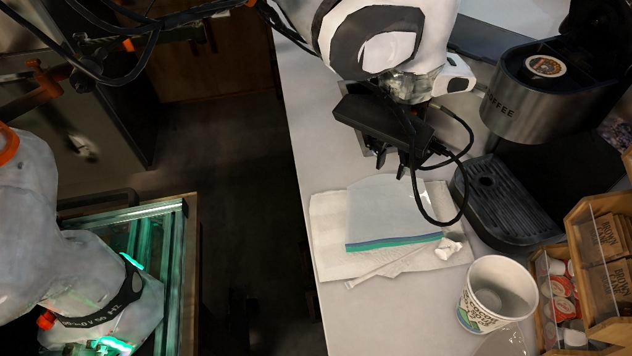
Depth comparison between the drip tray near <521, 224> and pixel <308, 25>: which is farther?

The drip tray near <521, 224>.

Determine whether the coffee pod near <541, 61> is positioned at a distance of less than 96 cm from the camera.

Yes.

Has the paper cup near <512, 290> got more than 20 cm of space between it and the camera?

Yes.

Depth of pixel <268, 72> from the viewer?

217.6 cm.

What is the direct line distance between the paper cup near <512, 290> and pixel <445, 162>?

24.0 cm.

